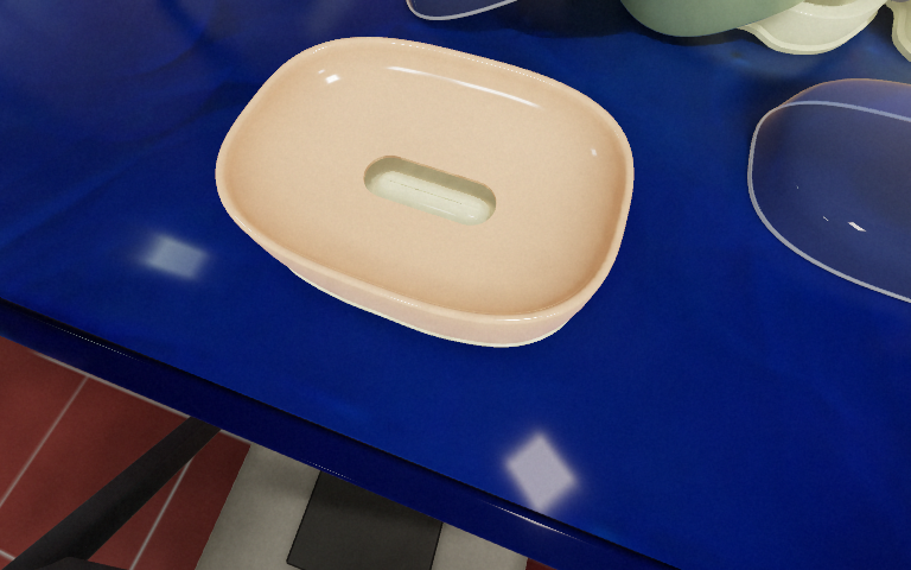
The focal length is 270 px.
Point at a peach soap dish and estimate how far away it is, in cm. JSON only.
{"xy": [562, 149], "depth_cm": 10.1}
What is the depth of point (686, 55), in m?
0.145
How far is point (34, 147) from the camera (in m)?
0.134
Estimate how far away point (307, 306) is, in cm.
10.8
